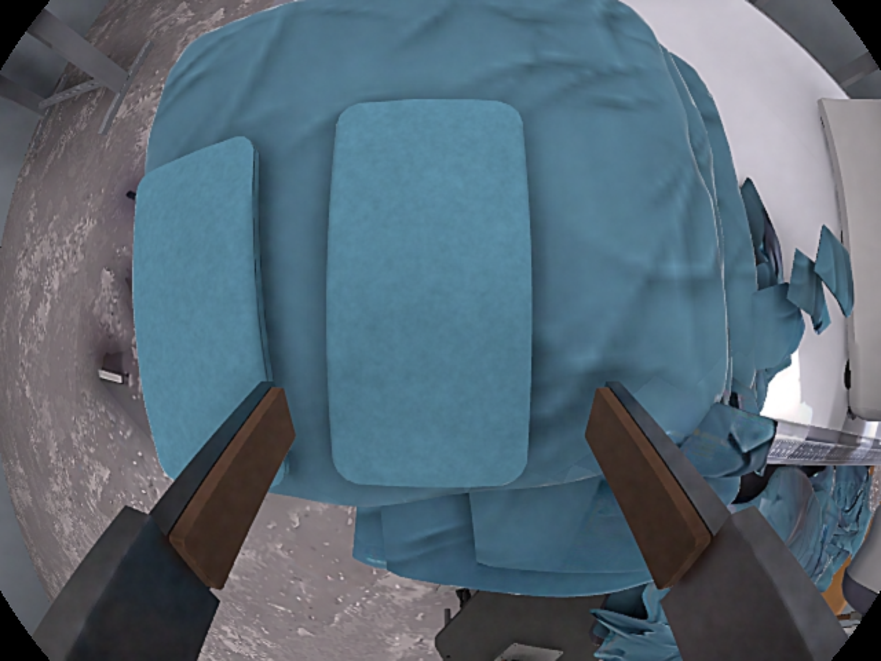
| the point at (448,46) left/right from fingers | Right: 0.3 centimeters |
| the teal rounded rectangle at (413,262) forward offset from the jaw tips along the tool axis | 2.8 centimeters |
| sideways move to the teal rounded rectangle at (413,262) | Left: 0.7 centimeters |
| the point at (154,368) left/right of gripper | Left |
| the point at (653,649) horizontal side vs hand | Right |
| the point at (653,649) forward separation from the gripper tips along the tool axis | 0.6 centimeters |
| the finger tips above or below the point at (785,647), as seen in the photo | Above |
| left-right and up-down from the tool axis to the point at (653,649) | Right: 22.5 centimeters, down: 34.3 centimeters |
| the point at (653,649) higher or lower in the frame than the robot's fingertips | Lower |
